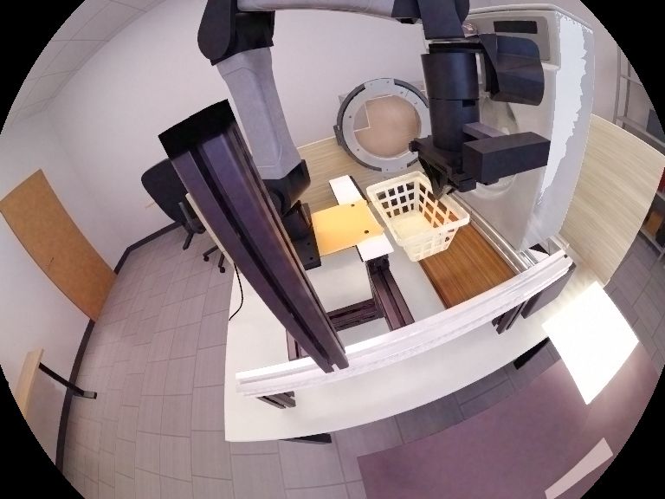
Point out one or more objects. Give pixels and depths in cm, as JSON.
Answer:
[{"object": "cream plastic basket", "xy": [421, 230], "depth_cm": 36.4}]

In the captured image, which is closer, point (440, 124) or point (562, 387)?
point (440, 124)

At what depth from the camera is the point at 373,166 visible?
24.01 inches

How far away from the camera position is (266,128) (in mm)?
298

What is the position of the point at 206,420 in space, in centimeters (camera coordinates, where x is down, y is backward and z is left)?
(103.5, -107.1, 76.3)

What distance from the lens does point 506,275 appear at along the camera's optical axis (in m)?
0.398

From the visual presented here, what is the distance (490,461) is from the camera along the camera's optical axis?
0.833 feet

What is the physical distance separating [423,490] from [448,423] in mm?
781

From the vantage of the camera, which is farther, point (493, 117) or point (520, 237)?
point (493, 117)

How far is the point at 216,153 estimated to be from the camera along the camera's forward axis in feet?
0.382

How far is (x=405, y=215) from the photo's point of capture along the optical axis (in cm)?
40.3

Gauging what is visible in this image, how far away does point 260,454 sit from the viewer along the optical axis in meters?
0.899

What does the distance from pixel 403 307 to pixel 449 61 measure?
35.1 centimetres

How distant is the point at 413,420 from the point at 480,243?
3.016 ft

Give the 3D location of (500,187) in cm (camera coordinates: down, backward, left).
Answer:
(-13.1, -41.6, -35.5)

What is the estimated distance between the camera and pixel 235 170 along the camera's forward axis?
0.125 meters

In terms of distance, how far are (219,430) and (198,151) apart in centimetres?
153.4
